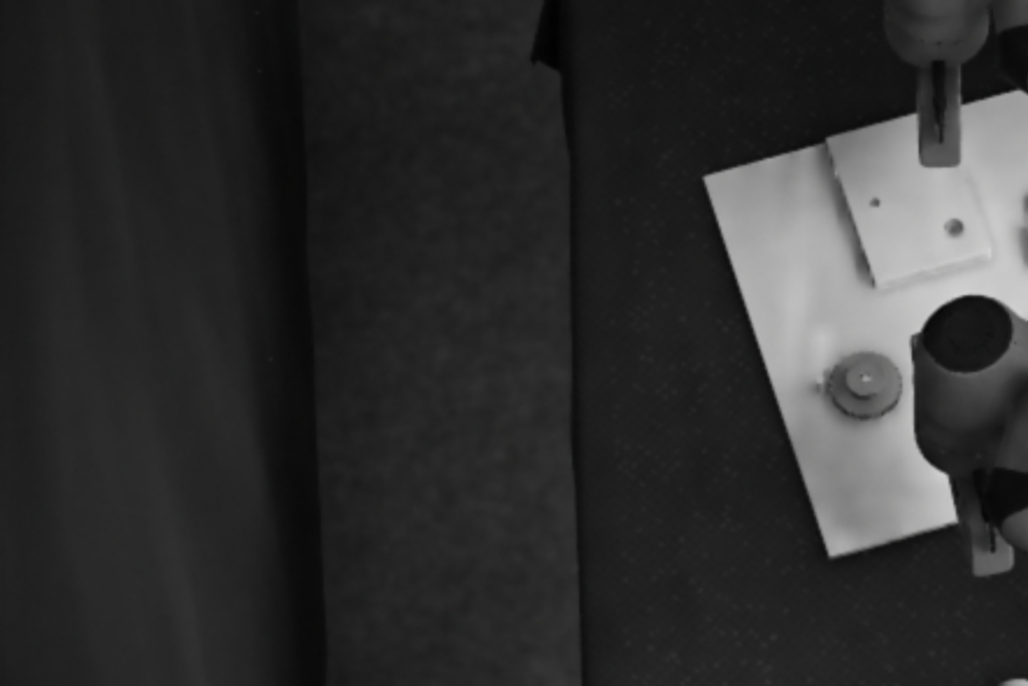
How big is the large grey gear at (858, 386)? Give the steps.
Real span ≈ 6.3 cm
Edge pixels: (827, 386), (901, 386)
Span in the image = 901 − 827 = 74 px
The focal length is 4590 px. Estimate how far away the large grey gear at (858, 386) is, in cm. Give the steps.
Depth = focal length × real span / span in the image = 4590 × 6.3 / 74 = 390.8 cm
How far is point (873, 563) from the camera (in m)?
3.888
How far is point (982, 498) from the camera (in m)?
3.584
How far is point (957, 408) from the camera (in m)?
3.588
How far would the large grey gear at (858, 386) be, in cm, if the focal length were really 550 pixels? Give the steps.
Depth = focal length × real span / span in the image = 550 × 6.3 / 74 = 46.8 cm
